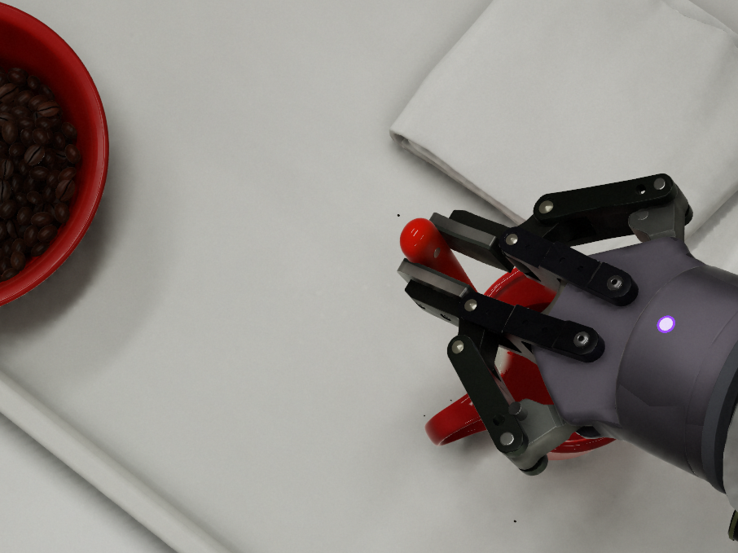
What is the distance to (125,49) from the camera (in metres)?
0.967

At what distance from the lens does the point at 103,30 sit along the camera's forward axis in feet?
3.180

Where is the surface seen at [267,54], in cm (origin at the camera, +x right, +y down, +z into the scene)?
(-5.3, -11.6, 96.4)

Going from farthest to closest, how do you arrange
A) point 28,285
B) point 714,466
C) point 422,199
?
1. point 422,199
2. point 28,285
3. point 714,466

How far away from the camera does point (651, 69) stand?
36.46 inches

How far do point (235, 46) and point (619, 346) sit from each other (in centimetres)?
34.4

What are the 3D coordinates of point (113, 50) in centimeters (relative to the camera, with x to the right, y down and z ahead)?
(-13.4, -11.8, 96.7)

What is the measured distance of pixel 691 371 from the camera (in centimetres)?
65.5

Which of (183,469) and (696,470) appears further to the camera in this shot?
(183,469)

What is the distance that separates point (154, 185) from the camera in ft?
3.120

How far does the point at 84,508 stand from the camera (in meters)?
0.922

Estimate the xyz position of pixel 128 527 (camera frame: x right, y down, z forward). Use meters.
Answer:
(-0.120, 0.125, 0.919)

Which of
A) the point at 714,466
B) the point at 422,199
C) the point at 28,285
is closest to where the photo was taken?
the point at 714,466

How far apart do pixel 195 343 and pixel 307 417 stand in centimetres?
6.8

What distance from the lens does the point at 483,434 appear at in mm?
919

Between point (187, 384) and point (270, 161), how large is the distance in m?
0.123

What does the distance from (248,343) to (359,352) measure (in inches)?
2.23

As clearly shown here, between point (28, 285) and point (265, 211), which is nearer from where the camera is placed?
point (28, 285)

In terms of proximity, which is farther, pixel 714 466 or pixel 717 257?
pixel 717 257

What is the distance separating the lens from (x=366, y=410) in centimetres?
92.3

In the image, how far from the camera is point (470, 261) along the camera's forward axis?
0.938 metres

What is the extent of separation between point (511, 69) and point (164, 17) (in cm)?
18.7

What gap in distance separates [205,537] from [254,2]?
0.281m
